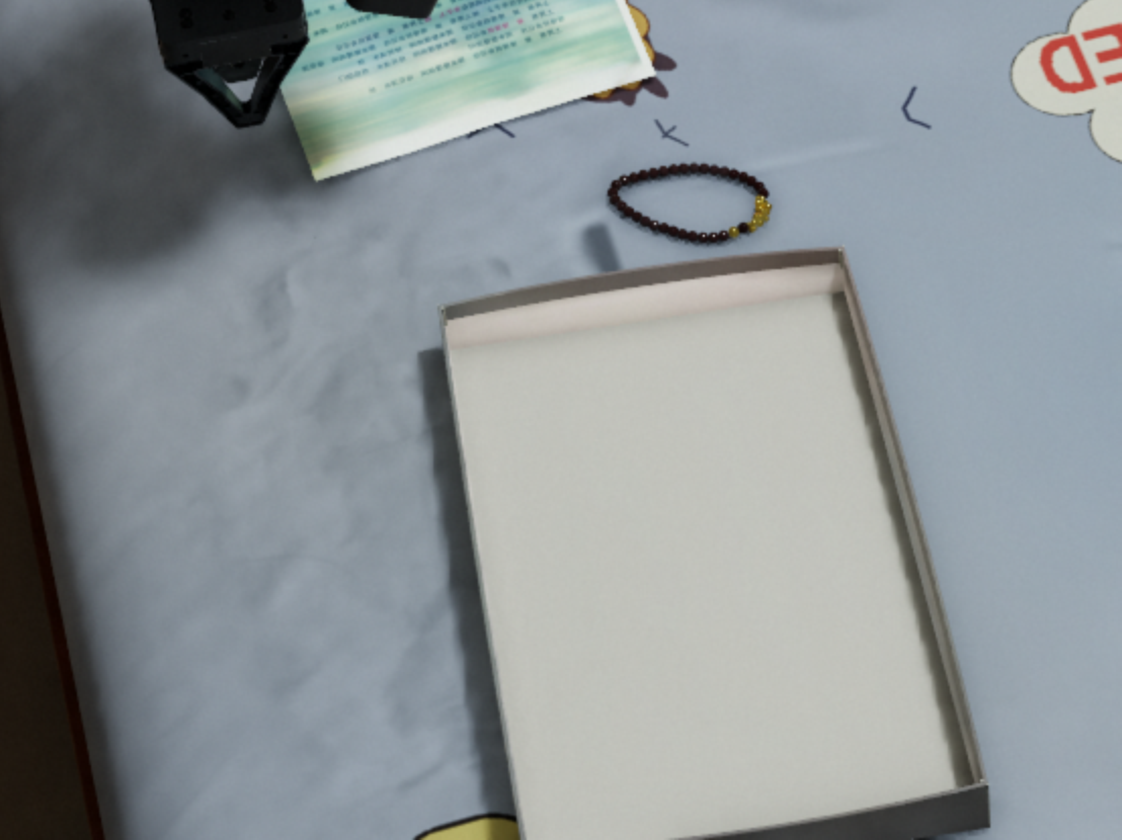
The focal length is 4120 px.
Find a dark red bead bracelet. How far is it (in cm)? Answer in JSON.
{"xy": [762, 207], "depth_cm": 195.6}
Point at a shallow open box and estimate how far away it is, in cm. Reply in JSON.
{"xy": [726, 484], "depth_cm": 184.4}
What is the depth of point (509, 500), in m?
1.85
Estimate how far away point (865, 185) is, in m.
1.97
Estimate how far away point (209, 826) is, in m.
1.78
